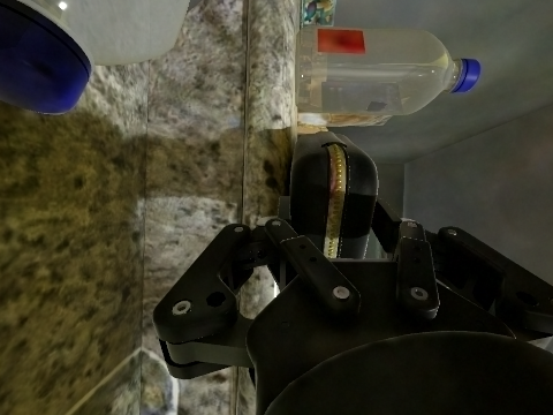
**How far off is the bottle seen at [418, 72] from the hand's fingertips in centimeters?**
14.8 cm.

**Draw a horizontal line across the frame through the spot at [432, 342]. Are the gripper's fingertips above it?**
Yes.

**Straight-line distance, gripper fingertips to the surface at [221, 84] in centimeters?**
13.1 cm.

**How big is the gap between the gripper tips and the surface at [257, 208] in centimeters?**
5.4 cm.

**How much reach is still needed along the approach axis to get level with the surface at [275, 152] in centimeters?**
2.4 cm.

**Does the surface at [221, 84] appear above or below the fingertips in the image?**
Above.

